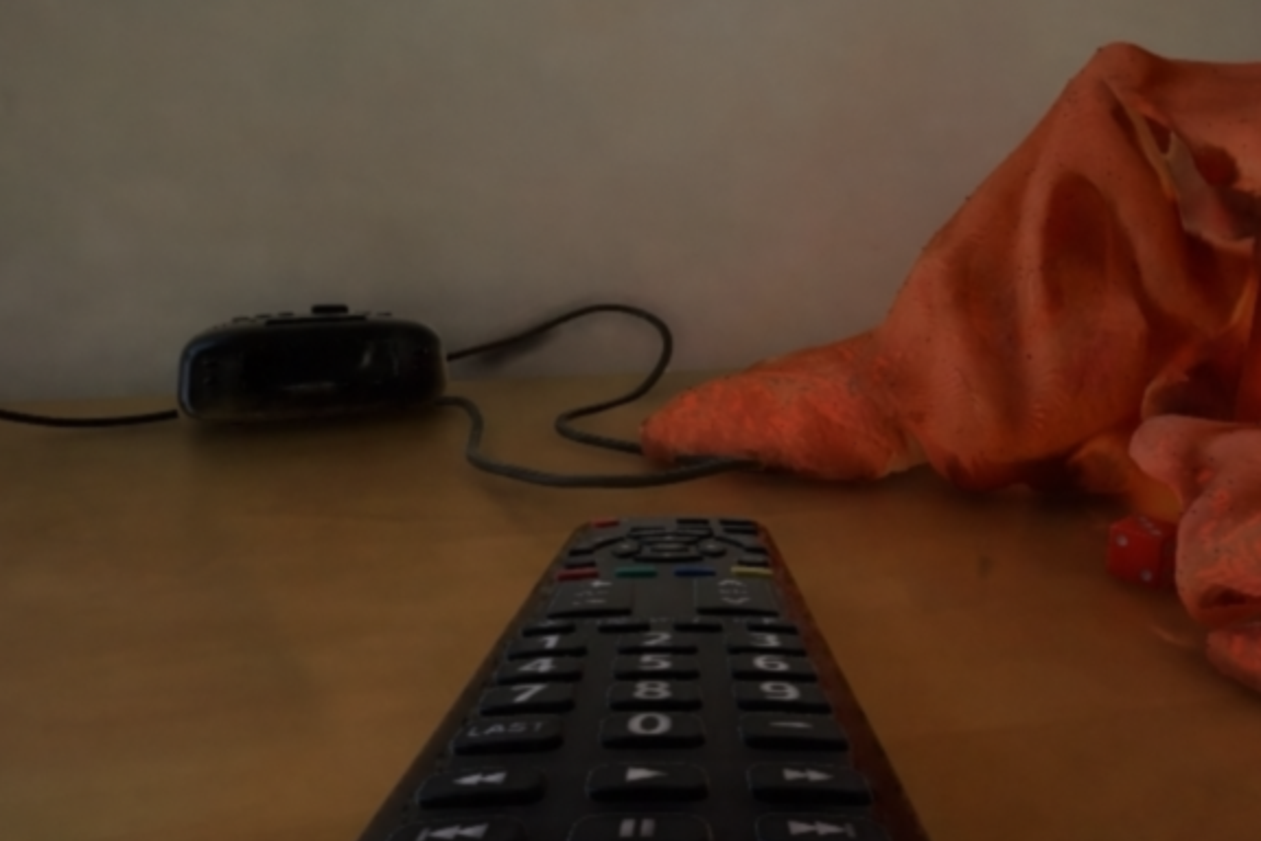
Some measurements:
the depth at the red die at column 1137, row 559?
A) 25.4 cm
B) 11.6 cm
A) 25.4 cm

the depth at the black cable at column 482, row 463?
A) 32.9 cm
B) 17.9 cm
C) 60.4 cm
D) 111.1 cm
A) 32.9 cm

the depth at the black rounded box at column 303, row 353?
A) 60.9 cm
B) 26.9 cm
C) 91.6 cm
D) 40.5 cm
D) 40.5 cm

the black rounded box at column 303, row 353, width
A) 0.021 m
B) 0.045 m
B) 0.045 m

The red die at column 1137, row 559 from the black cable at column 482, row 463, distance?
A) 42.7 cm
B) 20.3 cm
B) 20.3 cm

